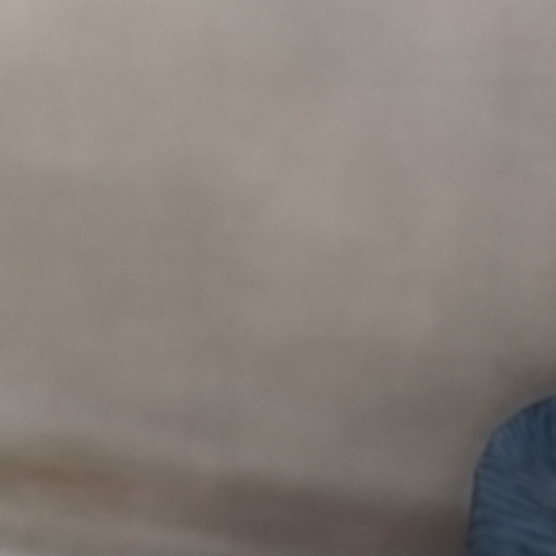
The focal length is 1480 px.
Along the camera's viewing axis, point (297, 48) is 118 millimetres out.
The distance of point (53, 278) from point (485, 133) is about 38 millimetres.
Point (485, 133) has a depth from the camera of 125 millimetres.
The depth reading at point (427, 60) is 120 millimetres.
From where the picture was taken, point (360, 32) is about 118 millimetres away.
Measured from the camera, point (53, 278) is 126 millimetres away.
